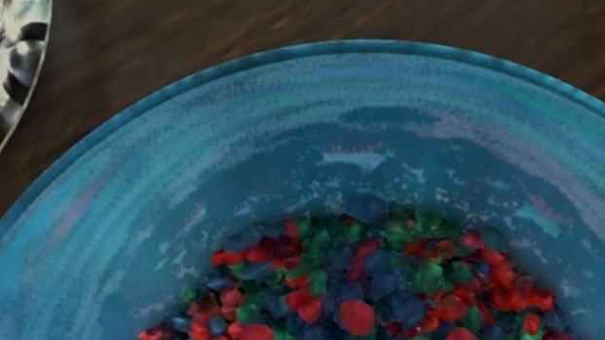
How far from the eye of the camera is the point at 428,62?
15.8 cm

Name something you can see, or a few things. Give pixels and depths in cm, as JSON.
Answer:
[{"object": "blue bowl", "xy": [580, 184], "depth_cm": 16.6}]

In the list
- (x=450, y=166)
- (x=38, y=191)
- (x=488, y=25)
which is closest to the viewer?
(x=38, y=191)

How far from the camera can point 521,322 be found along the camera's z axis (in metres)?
0.20

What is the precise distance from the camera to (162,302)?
0.653 ft

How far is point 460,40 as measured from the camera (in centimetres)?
25.5

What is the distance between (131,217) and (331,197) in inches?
1.98

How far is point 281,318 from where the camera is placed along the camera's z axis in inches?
7.93

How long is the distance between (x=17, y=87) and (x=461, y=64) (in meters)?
0.12

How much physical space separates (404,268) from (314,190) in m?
0.03

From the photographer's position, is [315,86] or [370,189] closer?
[315,86]

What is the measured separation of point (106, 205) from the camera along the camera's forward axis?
17.1 centimetres

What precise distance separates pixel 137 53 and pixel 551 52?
0.442 ft

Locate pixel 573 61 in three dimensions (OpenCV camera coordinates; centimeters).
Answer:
(8.9, -3.6, 25.4)

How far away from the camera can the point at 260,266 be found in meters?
0.20

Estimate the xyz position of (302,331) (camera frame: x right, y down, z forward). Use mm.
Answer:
(0, 40, 196)

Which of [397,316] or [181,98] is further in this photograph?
[397,316]

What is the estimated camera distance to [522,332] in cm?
19.3
